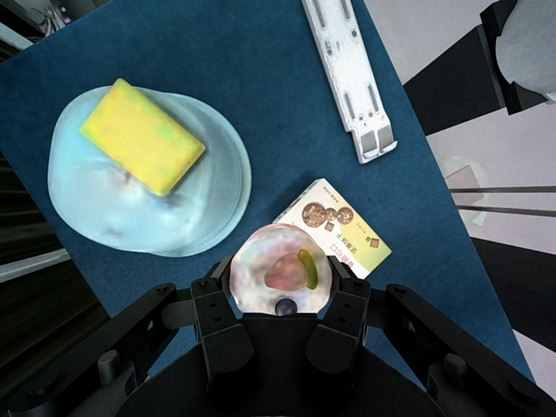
What's the yellow sponge block's width? Measure in inches. Answer: Roughly 2.8 in.
The round toy cake or the yellow sponge block: which one is nearer the camera? Answer: The round toy cake.
Where along the depth axis is the white folding stand, counting from the camera? Measure in inches. Answer: Roughly 12.1 in.
